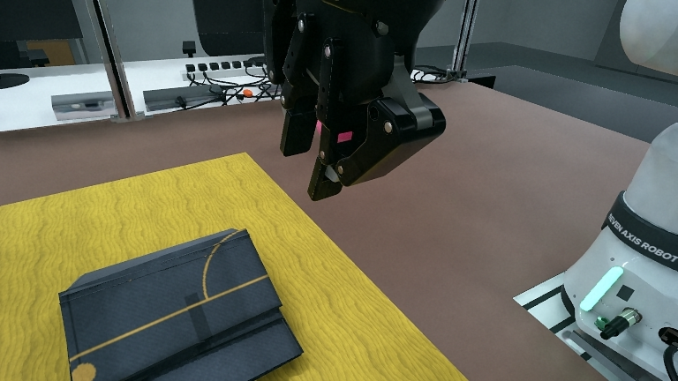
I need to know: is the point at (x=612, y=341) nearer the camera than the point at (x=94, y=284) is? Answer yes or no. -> No.
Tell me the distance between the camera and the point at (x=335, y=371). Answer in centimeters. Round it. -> 29
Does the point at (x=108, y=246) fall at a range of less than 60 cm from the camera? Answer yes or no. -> Yes.
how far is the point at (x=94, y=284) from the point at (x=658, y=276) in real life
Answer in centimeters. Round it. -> 54
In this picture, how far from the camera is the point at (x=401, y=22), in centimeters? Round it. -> 14
